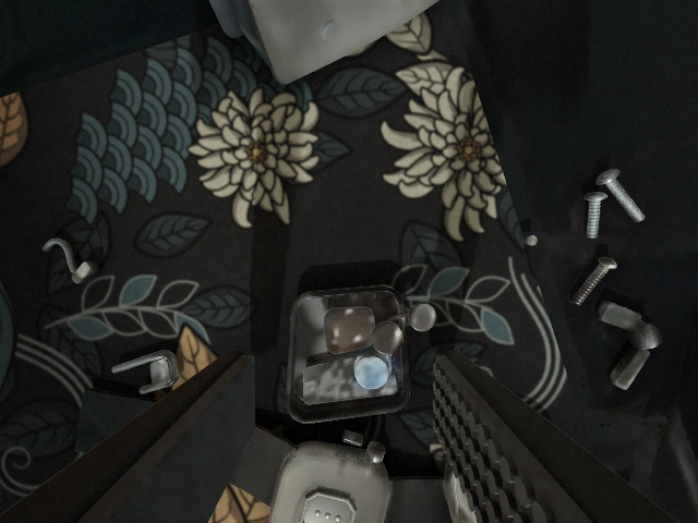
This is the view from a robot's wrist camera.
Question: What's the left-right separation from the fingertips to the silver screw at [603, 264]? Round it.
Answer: Right by 8cm.

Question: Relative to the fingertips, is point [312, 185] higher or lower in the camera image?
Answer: Higher.

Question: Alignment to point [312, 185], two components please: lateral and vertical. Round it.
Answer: Left by 1cm and up by 6cm.

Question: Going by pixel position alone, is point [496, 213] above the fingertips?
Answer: Yes.

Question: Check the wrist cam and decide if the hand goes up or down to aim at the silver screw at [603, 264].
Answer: Up.

